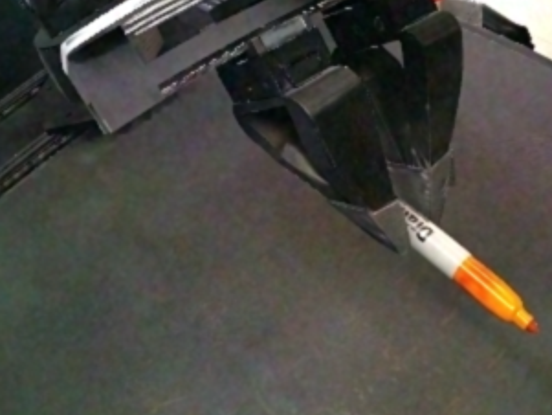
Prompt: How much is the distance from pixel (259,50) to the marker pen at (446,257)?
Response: Just about 95 millimeters.

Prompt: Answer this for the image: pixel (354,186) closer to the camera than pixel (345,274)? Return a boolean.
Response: True

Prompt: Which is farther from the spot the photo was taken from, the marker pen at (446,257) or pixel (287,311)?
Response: Probably pixel (287,311).

